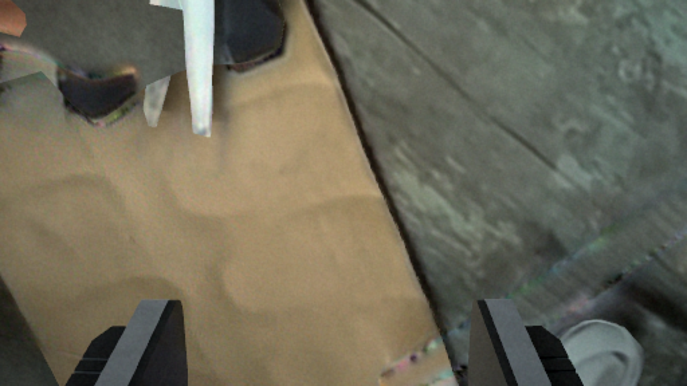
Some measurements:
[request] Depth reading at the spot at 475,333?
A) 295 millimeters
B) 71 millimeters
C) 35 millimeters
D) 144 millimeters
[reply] D) 144 millimeters
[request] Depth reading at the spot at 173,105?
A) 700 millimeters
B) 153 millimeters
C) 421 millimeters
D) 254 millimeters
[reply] D) 254 millimeters
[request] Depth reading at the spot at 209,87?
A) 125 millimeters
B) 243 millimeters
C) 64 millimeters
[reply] B) 243 millimeters
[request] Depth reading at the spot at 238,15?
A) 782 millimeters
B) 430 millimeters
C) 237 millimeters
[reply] C) 237 millimeters
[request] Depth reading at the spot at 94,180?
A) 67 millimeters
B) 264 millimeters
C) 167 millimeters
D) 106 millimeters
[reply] B) 264 millimeters
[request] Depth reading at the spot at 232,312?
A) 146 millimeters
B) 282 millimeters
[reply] B) 282 millimeters
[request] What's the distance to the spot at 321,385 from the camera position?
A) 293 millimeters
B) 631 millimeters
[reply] A) 293 millimeters
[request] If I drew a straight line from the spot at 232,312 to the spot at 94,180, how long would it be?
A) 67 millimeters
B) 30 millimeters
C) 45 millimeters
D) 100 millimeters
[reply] A) 67 millimeters
